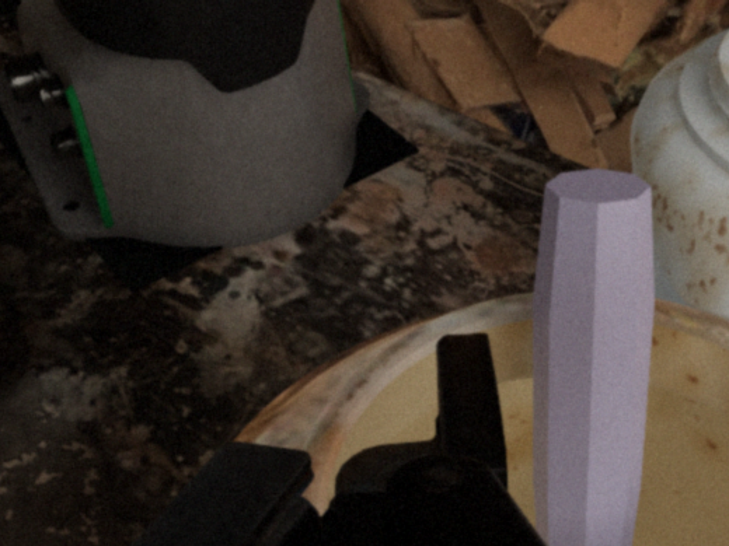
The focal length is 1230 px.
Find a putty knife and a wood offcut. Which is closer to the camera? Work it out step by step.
Putty knife: pixel (581, 440), depth ≈ 24.7 cm
Wood offcut: pixel (474, 87), depth ≈ 122.3 cm
Comparison: 24.7 < 122.3
Answer: putty knife
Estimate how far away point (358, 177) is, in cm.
63.1
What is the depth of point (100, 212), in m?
0.595
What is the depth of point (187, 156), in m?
0.567
